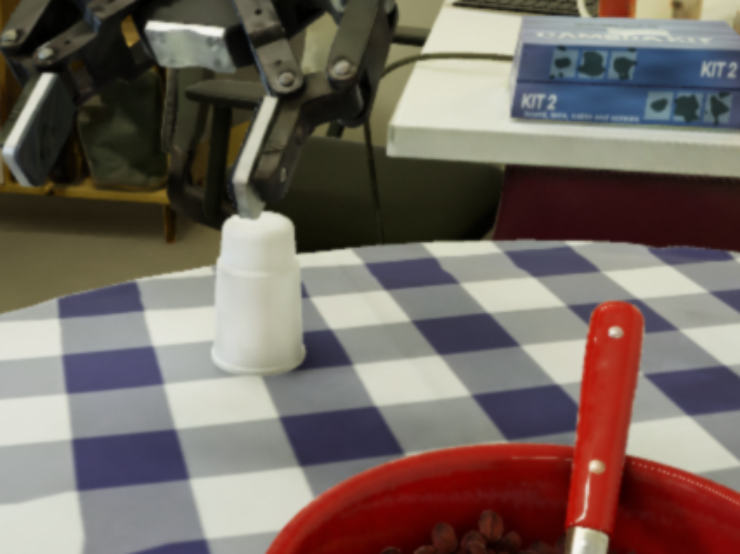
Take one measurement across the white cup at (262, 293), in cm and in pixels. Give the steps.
Real size ≈ 4.0 cm
Edge pixels: (215, 293), (301, 293)
Apparent size = 301 − 215 = 86 px
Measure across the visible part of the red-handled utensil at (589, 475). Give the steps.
Real size ≈ 1.5 cm
Edge pixels: (572, 473), (621, 479)
Apparent size = √((621 − 572)² + (479 − 473)²) = 49 px
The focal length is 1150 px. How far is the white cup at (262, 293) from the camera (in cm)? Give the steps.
Distance = focal length × real size ÷ apparent size = 1150 × 4.0 ÷ 86 = 53.5 cm
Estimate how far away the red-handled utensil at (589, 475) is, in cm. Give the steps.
Distance = focal length × real size ÷ apparent size = 1150 × 1.5 ÷ 49 = 35.2 cm
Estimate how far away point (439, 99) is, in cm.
105.8
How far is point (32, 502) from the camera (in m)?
0.430
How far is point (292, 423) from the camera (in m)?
0.490
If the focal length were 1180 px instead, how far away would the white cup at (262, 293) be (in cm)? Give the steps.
Distance = focal length × real size ÷ apparent size = 1180 × 4.0 ÷ 86 = 54.9 cm
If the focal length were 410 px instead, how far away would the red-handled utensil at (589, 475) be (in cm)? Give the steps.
Distance = focal length × real size ÷ apparent size = 410 × 1.5 ÷ 49 = 12.6 cm
